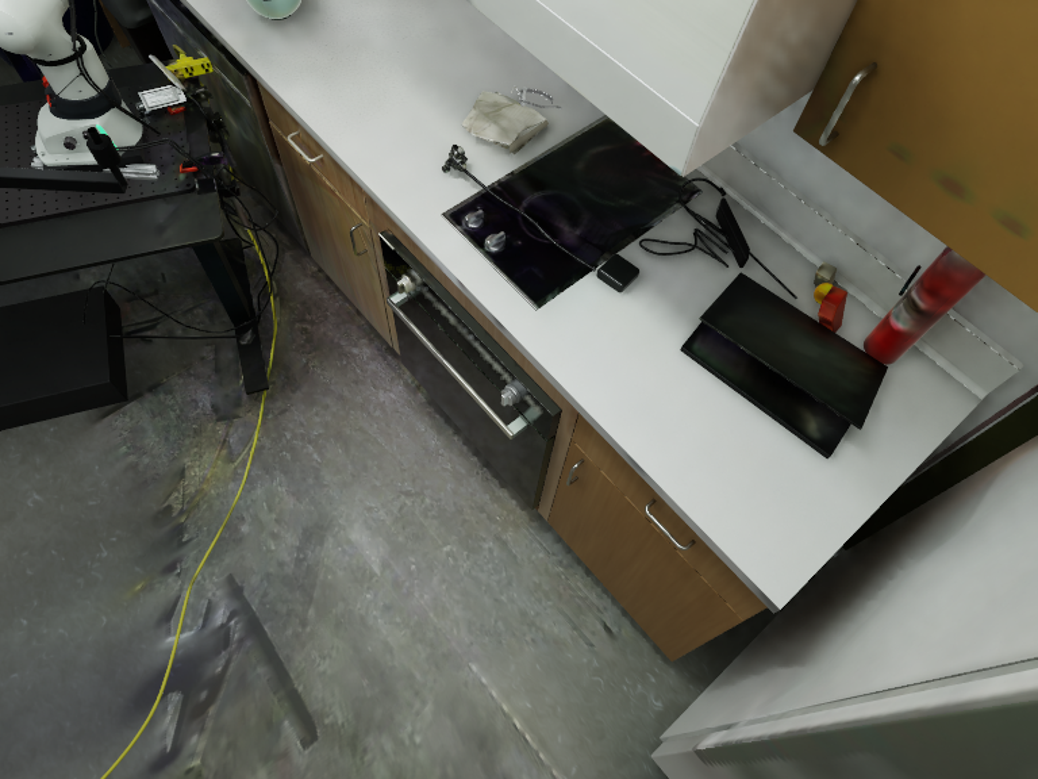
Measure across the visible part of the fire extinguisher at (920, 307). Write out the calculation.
Actual span ≈ 8.8 cm
Edge pixels: (901, 288), (935, 323)
Span in pixels = √((935 - 901)² + (323 - 288)²) = 49 px
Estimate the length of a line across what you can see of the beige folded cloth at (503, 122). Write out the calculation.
Actual span ≈ 16.0 cm
Edge pixels: (473, 107), (533, 137)
Span in pixels = √((533 - 473)² + (137 - 107)²) = 67 px
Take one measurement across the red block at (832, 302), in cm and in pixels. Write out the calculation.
Actual span ≈ 8.1 cm
Edge pixels: (827, 328), (836, 286)
Span in pixels = √((836 - 827)² + (328 - 286)²) = 43 px
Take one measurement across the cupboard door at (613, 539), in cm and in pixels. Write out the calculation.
Actual span ≈ 48.1 cm
Edge pixels: (559, 481), (708, 641)
Span in pixels = √((708 - 559)² + (641 - 481)²) = 219 px
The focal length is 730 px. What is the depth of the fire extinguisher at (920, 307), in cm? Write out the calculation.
Distance from the camera = focal length · actual span / span in pixels = 730 · 8.8 / 49 = 131.1 cm
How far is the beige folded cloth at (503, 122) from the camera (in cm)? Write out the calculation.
Distance from the camera = focal length · actual span / span in pixels = 730 · 16.0 / 67 = 174.3 cm
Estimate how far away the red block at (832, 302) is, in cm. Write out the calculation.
Distance from the camera = focal length · actual span / span in pixels = 730 · 8.1 / 43 = 137.5 cm
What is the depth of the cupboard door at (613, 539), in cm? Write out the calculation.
Distance from the camera = focal length · actual span / span in pixels = 730 · 48.1 / 219 = 160.3 cm
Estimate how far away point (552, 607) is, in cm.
202.4
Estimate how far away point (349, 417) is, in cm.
226.2
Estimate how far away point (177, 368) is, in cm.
230.9
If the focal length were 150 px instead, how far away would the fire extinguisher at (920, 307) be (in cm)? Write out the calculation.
Distance from the camera = focal length · actual span / span in pixels = 150 · 8.8 / 49 = 26.9 cm
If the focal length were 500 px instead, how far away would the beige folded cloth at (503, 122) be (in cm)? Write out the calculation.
Distance from the camera = focal length · actual span / span in pixels = 500 · 16.0 / 67 = 119.4 cm
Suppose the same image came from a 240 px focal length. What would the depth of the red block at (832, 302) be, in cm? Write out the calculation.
Distance from the camera = focal length · actual span / span in pixels = 240 · 8.1 / 43 = 45.2 cm
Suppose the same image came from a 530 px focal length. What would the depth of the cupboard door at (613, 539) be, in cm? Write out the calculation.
Distance from the camera = focal length · actual span / span in pixels = 530 · 48.1 / 219 = 116.4 cm
